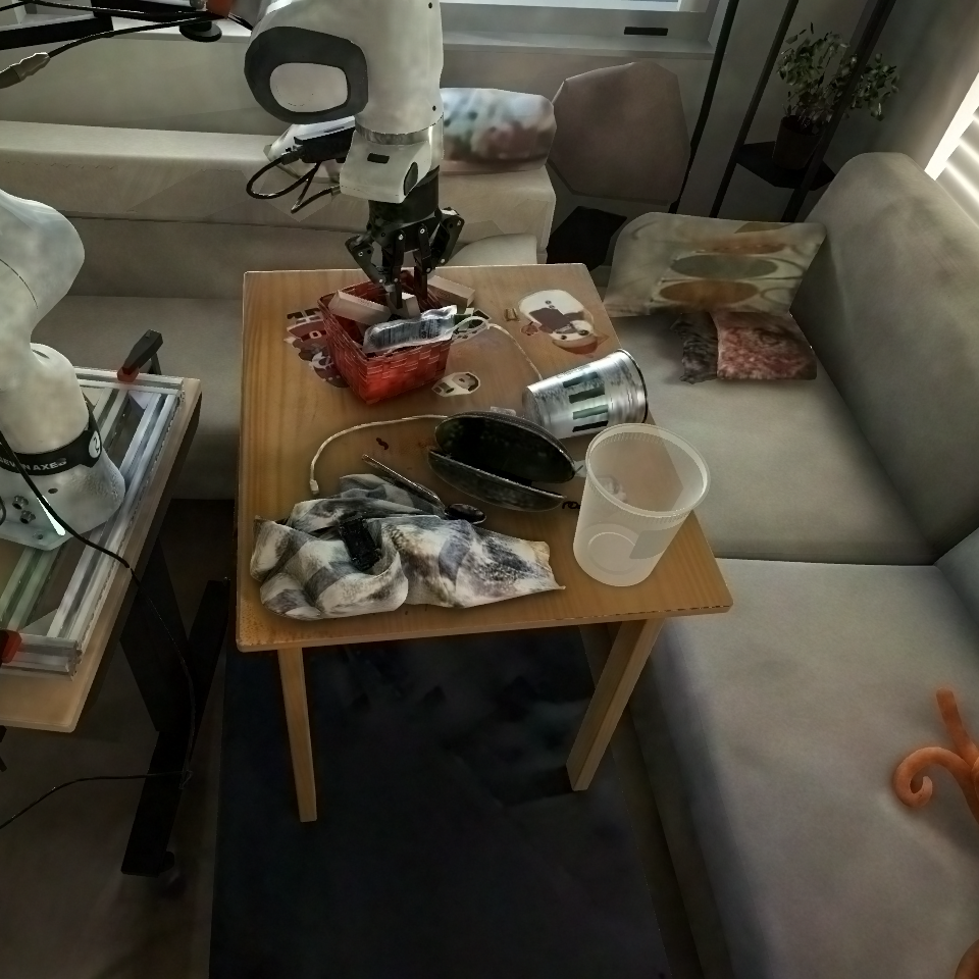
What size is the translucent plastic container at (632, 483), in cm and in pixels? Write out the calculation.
Physical span: about 16.5 cm
Edge pixels: (579, 565), (674, 433)
Span in the image = sqrt((674 - 579)^2 + (565 - 433)^2) = 163 px
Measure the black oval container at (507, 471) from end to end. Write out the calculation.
Physical span: about 15.7 cm
Edge pixels: (434, 434), (565, 482)
Span in the image = sqrt((565 - 434)^2 + (482 - 434)^2) = 140 px
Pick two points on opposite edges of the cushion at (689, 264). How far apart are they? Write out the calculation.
Physical span: about 44.8 cm
Edge pixels: (611, 264), (809, 264)
Span in the image = 809 - 611 = 198 px
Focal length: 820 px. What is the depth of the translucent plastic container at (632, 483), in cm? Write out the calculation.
Distance = focal length * physical span / span in the image = 820 * 16.5 / 163 = 83.0 cm
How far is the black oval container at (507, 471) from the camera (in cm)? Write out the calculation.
Distance = focal length * physical span / span in the image = 820 * 15.7 / 140 = 92.0 cm
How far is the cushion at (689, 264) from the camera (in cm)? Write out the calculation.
Distance = focal length * physical span / span in the image = 820 * 44.8 / 198 = 185.5 cm
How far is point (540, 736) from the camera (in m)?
1.302
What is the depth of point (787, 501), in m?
1.634
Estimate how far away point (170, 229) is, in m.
2.056
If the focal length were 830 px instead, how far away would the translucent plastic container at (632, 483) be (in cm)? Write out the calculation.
Distance = focal length * physical span / span in the image = 830 * 16.5 / 163 = 84.0 cm
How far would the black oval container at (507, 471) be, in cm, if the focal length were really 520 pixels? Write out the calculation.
Distance = focal length * physical span / span in the image = 520 * 15.7 / 140 = 58.3 cm
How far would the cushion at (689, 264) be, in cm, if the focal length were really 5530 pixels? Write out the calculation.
Distance = focal length * physical span / span in the image = 5530 * 44.8 / 198 = 1251.2 cm
